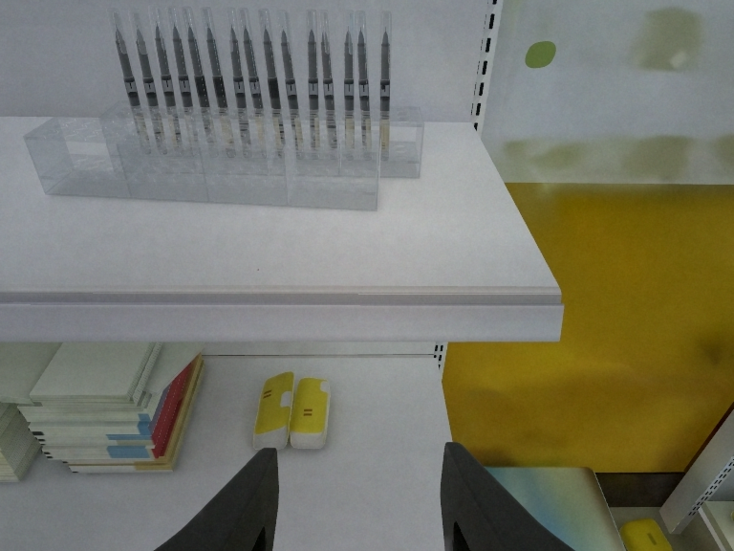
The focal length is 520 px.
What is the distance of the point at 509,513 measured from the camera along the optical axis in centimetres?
7.4

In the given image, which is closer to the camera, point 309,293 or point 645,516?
point 309,293

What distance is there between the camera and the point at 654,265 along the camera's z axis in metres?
0.919

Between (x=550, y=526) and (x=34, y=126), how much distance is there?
1.188 m

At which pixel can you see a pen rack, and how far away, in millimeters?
(155, 187), 480 millimeters

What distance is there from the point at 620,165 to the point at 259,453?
83.4cm

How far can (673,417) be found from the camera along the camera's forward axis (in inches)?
47.21

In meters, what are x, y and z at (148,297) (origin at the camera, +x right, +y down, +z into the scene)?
(-0.153, 0.016, 0.361)

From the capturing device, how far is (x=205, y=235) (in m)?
0.419

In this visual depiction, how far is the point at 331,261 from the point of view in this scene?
0.393m

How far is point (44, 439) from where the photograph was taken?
672 mm

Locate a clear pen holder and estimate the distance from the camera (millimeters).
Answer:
(406, 167), 527 millimeters

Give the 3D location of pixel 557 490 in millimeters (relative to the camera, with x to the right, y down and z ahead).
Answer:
(440, 495, 1191)

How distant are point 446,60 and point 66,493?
0.739 m

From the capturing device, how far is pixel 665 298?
970mm

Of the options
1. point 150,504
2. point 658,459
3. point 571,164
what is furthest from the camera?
point 658,459

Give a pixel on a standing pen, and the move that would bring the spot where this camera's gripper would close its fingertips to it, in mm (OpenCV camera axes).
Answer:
[313,50], offset (-48, -249, 371)

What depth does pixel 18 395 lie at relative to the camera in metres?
0.611

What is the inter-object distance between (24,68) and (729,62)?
898mm

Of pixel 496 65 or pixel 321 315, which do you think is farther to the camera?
pixel 496 65
